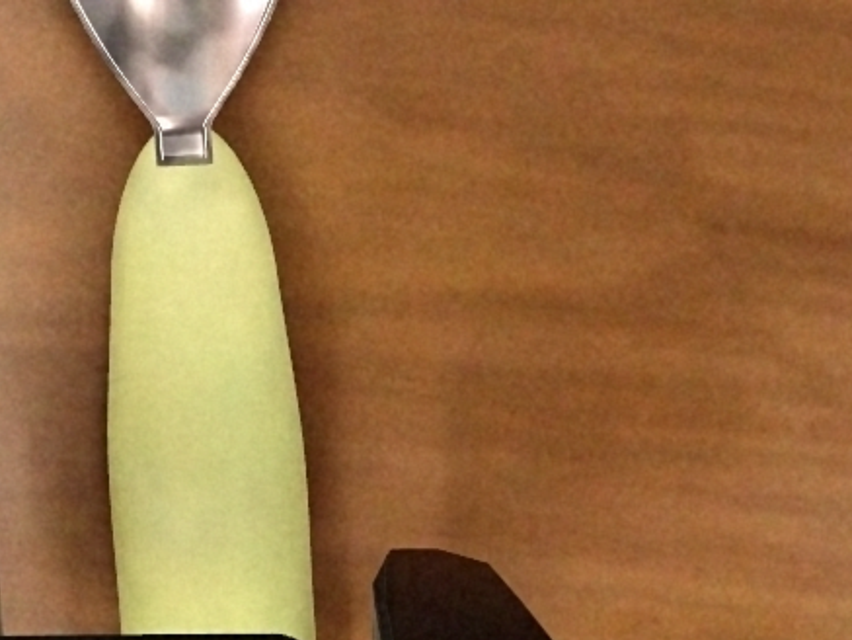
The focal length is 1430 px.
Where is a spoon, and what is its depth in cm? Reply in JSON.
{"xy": [201, 317], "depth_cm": 14.7}
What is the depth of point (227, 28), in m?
0.144
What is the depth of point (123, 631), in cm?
16.3
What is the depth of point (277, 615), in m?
0.159
